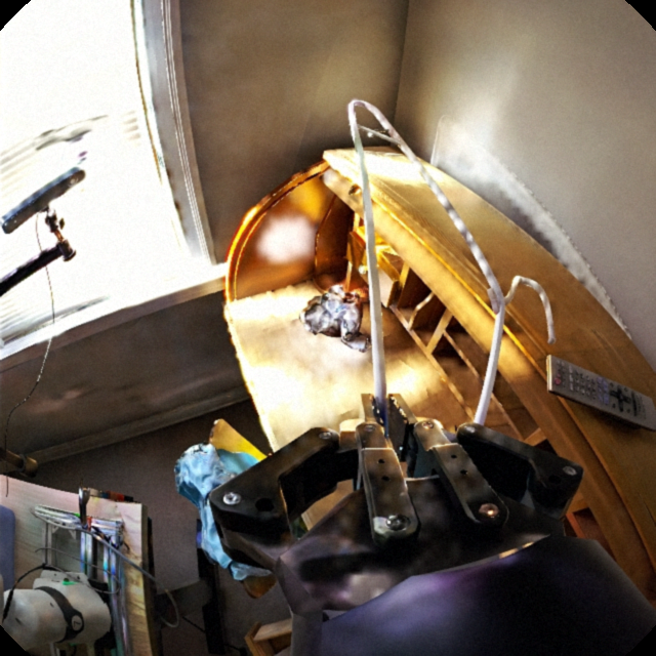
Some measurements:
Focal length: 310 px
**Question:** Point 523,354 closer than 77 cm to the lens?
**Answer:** Yes

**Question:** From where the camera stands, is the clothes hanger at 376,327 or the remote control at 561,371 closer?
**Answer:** The clothes hanger

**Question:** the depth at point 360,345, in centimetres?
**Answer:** 82.1 cm

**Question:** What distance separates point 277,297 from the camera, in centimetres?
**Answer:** 92.4 cm

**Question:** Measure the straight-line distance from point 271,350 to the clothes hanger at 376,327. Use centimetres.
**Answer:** 65.9 cm

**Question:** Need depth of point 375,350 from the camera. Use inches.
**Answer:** 6.6 in

